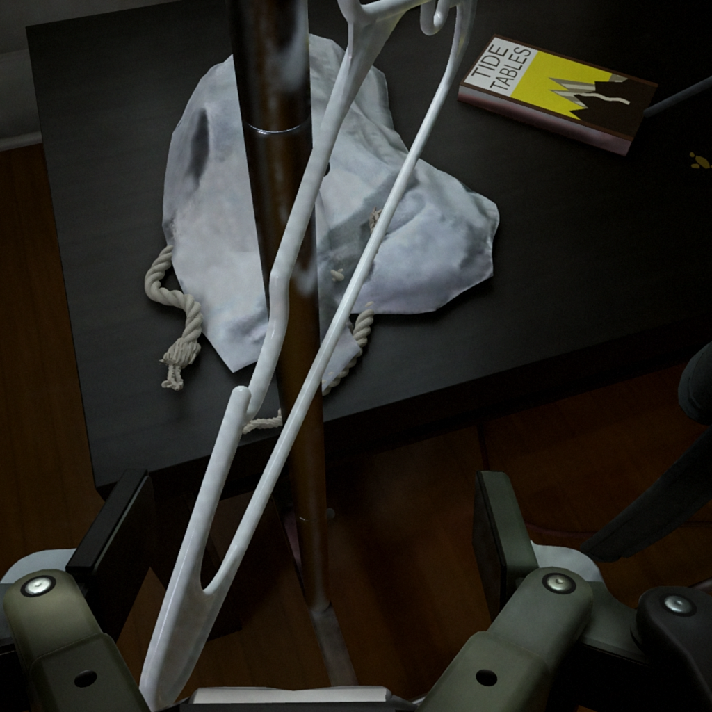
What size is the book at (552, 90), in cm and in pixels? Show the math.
True span ≈ 17.1 cm
Edges: (472, 64), (642, 120)
Span in the image = √((642 − 472)² + (120 − 64)²) = 179 px
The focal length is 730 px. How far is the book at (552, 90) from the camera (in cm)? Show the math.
Distance = focal length × true span ÷ span in the image = 730 × 17.1 ÷ 179 = 69.7 cm
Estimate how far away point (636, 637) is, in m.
0.122
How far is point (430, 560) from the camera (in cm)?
92.2
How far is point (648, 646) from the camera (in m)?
0.120
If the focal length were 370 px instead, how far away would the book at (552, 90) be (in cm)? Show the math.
Distance = focal length × true span ÷ span in the image = 370 × 17.1 ÷ 179 = 35.3 cm
